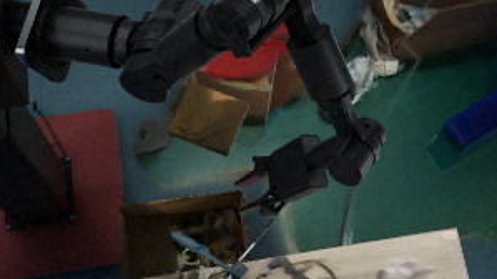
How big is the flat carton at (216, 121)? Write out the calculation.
Physical size ≈ 16.6 cm
Endpoints: (177, 106), (239, 130)
Size in pixels = √((239 − 177)² + (130 − 106)²) = 66 px
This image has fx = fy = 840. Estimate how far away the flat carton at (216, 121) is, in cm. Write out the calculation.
Depth = focal length × physical size / size in pixels = 840 × 16.6 / 66 = 211.3 cm
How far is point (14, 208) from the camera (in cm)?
226.1
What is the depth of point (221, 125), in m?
2.125
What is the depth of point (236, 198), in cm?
235.8
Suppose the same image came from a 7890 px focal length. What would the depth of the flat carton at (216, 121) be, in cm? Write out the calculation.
Depth = focal length × physical size / size in pixels = 7890 × 16.6 / 66 = 1984.5 cm
